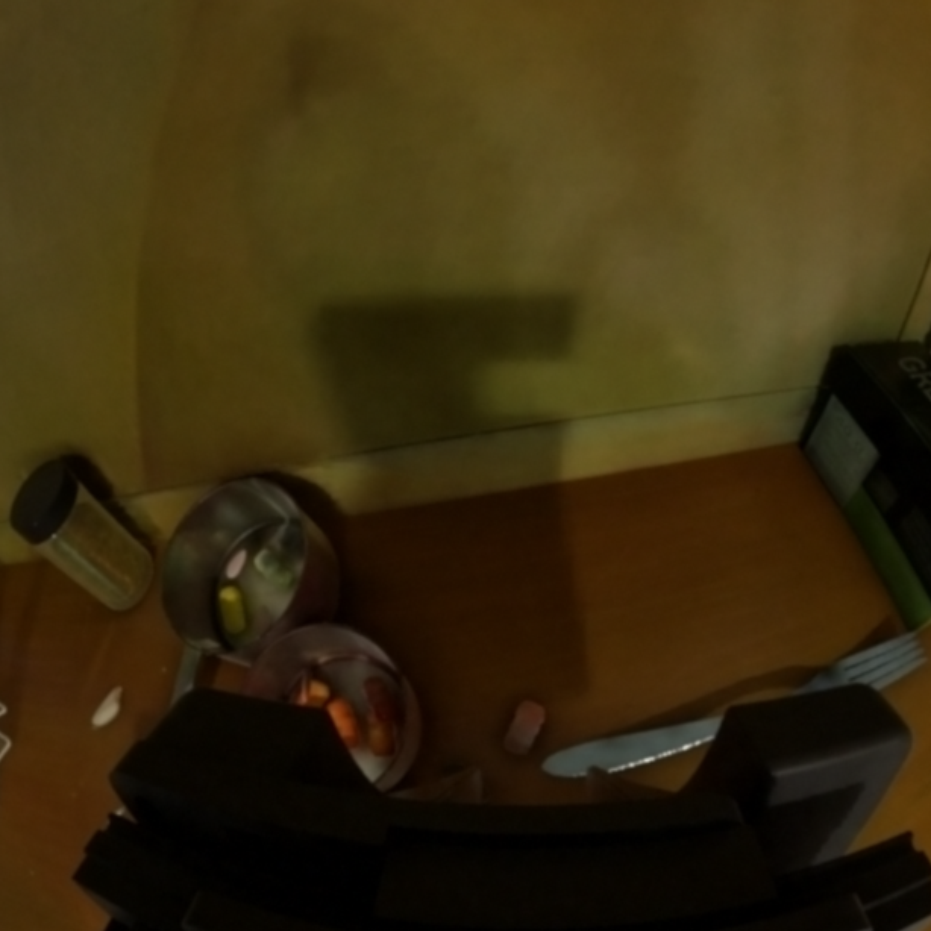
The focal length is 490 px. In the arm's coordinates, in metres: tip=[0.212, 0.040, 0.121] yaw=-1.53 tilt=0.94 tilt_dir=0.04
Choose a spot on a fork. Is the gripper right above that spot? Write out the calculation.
Fork: at (680, 737)
Where the gripper would land: (534, 782)
Offset right in the image ≈ 0.059 m
Offset up in the image ≈ 0.015 m
Image right, in the arm's axes = (cos(yaw), sin(yaw)) = (cos(-1.53), sin(-1.53)) = (0.041, -0.999)
Image up, in the arm's axes = (-sin(yaw), cos(yaw)) = (0.999, 0.041)
Move = offset right · image right + offset up · image up = 0.059 · (0.041, -0.999) + 0.015 · (0.999, 0.041) = (0.017, -0.058) m
Target = tip + move = (0.212, 0.040) + (0.017, -0.058) = (0.229, -0.018) m
Distance to move = √(0.017² + (-0.058)²) = 0.060 m
Lined up (within 0.02 m)? 0.060 ≥ 0.02, so no
